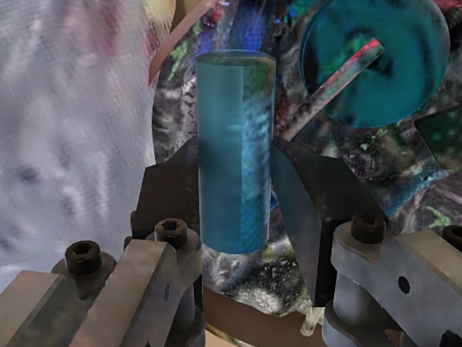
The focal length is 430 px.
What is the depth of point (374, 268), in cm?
6.4
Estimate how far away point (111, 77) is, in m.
0.115
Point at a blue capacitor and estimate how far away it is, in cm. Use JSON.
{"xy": [248, 104], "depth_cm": 11.6}
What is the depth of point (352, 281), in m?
0.071
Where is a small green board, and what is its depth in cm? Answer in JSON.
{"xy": [454, 135], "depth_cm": 13.9}
